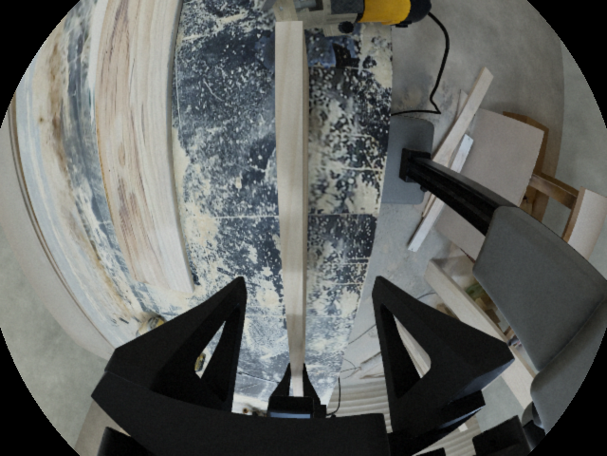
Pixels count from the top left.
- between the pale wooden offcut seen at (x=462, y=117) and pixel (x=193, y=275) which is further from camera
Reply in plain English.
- Between the pale wooden offcut seen at (x=462, y=117) and pixel (x=193, y=275), the more distant from the lens is the pale wooden offcut seen at (x=462, y=117).
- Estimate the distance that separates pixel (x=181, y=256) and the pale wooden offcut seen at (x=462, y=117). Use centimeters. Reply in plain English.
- A straight line from pixel (x=181, y=256) to the pale wooden offcut seen at (x=462, y=117) would be 152.3 cm long.
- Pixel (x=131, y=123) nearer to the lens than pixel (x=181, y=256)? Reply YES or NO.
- YES
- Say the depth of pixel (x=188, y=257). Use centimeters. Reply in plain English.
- The distance between the lens and pixel (x=188, y=257) is 40.6 cm.
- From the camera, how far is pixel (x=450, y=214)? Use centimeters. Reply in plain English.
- Seen from the camera, pixel (x=450, y=214) lies at a depth of 124.7 cm.
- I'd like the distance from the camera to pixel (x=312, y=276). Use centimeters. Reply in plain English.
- Pixel (x=312, y=276) appears at a camera distance of 42.2 cm.
